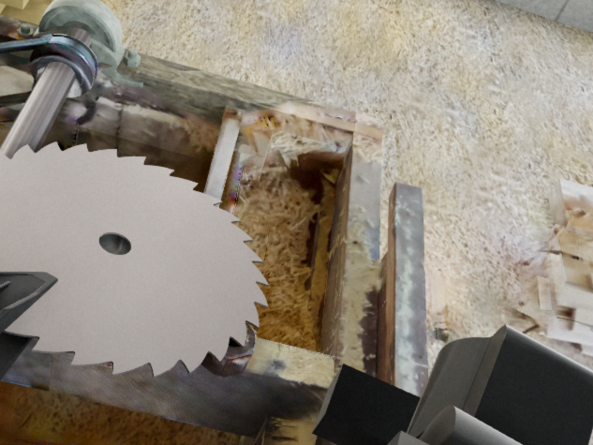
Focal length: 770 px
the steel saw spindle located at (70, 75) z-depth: 872mm
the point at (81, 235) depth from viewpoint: 697mm
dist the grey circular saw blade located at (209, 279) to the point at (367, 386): 407mm
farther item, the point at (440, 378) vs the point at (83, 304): the point at (83, 304)
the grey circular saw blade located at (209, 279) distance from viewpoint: 723mm
